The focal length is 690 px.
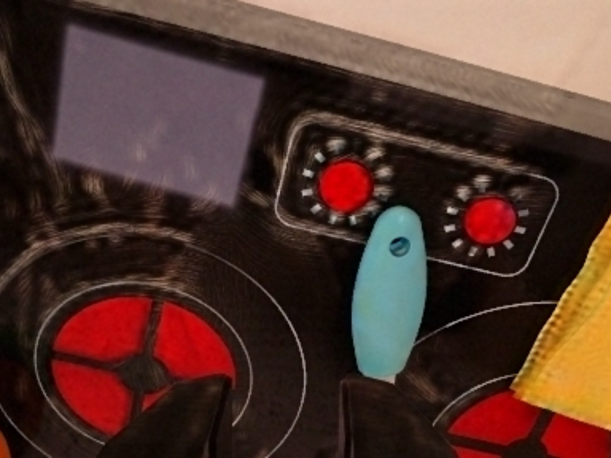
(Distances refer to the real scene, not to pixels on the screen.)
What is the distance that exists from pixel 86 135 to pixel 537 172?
10.7 centimetres

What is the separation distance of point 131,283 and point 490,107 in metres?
0.10

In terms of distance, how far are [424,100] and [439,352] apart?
0.07 meters

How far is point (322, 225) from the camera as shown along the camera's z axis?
0.17 metres

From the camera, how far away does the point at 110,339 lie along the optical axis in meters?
0.19

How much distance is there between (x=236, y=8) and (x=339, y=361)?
97 millimetres

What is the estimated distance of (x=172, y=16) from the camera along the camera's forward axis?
0.489 ft

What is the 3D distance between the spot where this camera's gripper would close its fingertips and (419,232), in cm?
5.6

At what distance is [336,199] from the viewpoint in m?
0.17

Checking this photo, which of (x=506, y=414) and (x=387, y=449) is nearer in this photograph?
(x=387, y=449)

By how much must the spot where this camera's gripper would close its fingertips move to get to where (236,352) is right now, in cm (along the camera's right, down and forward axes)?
(-1.4, -0.5, 5.2)

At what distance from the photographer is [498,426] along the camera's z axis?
0.20 meters

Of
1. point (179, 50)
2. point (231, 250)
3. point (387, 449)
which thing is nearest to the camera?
point (387, 449)

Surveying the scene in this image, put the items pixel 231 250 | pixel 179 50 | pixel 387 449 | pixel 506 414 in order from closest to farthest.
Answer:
pixel 387 449
pixel 179 50
pixel 231 250
pixel 506 414

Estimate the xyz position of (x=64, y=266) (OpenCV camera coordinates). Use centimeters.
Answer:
(-6.2, 1.0, 17.8)

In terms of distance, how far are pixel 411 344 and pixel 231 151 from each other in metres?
0.07

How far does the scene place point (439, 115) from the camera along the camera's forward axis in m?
0.16

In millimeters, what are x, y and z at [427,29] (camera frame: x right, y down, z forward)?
(27, -45, 154)

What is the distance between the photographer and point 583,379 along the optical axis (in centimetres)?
17.8

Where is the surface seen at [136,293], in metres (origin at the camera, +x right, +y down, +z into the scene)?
(-0.045, 0.017, 0.181)

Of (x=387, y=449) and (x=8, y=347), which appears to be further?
(x=8, y=347)

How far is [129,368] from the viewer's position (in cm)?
19.2

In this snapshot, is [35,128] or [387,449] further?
[35,128]

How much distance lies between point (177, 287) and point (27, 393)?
58 mm

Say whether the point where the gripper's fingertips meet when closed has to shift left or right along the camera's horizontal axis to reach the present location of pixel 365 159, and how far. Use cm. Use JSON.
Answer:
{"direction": "right", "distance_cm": 1.9}

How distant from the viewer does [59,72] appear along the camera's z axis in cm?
15.5

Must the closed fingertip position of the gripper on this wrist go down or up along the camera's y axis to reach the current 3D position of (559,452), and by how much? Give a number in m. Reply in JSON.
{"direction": "down", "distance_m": 0.027}
